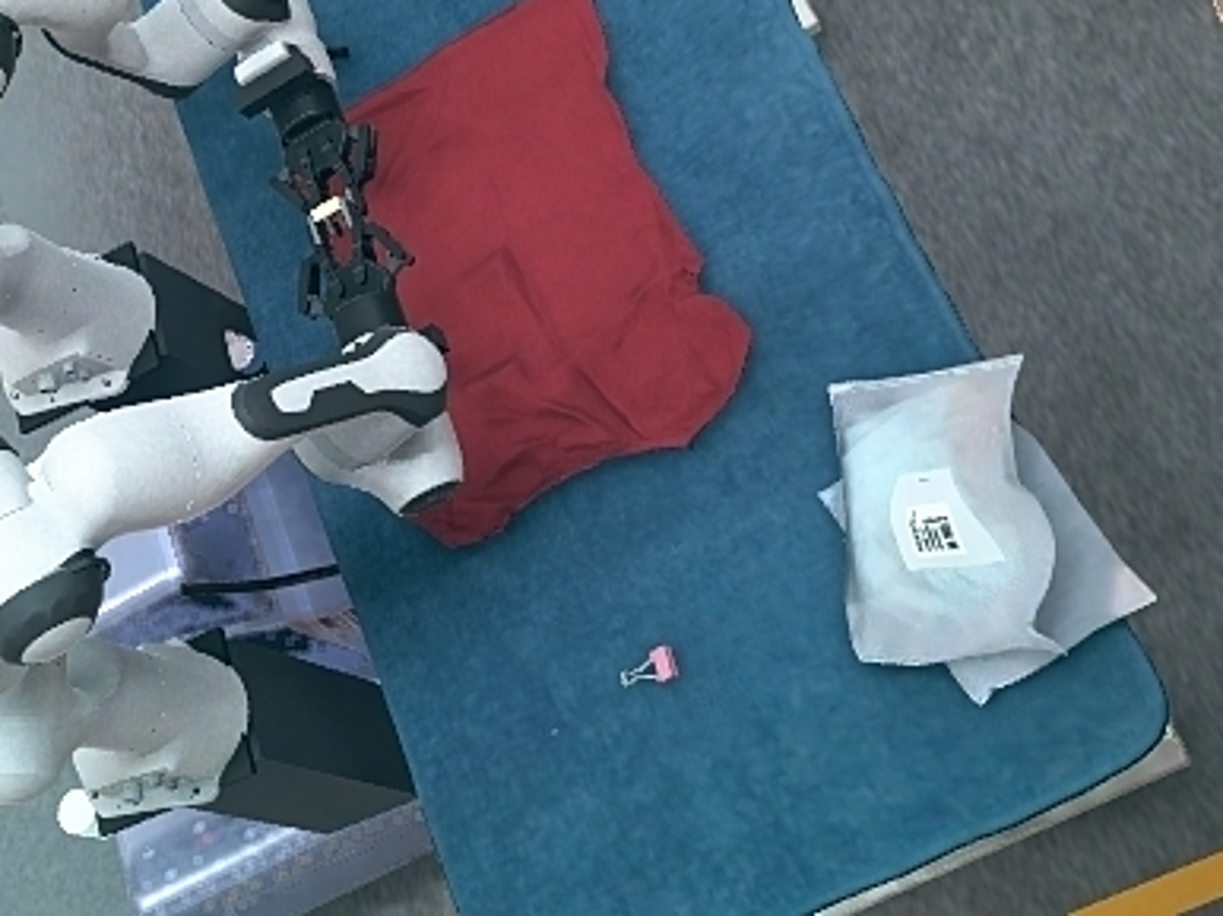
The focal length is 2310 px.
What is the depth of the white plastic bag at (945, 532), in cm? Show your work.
Real size ~ 27.6 cm
Edges: (928, 374), (959, 658)
Size in the image = sqrt((959 - 928)**2 + (658 - 374)**2) = 286 px
Distance = focal length * real size / size in the image = 2310 * 27.6 / 286 = 222.9 cm
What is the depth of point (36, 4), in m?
2.236
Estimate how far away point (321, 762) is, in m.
2.614
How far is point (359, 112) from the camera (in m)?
2.677
